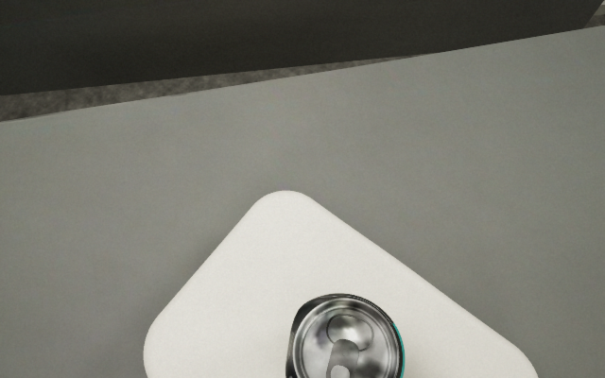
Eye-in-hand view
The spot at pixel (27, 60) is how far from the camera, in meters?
1.381 m.

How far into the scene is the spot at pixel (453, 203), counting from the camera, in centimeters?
47.1 cm.

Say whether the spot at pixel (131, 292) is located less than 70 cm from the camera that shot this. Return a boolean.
True

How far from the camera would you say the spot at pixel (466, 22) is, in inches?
55.3 in.

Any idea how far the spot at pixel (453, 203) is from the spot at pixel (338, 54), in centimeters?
112.1 cm.

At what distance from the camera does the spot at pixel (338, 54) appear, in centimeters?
148.6 cm.

